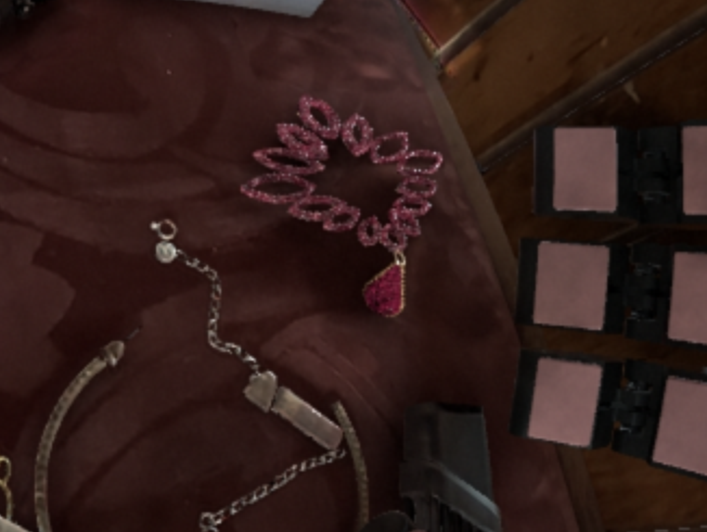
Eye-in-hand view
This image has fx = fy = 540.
The distance from the camera to point (129,446) comes out to 11.1 cm.
The distance from the camera to the pink jewelry at (391,305) comes out to 15.7 cm.
The distance from the camera to point (98,433) comes out to 10.8 cm.
The distance from the camera to the curved jewelry at (61,407) comes out to 10.2 cm.
The distance from the camera to point (426,526) comes out to 13.4 cm.
The distance from the camera to point (313,51) comes out to 19.5 cm.
Point (31,222) has a depth from the camera of 11.6 cm.
A string stretched from the curved jewelry at (61,407) to the pink jewelry at (391,305) would measure 9.4 cm.
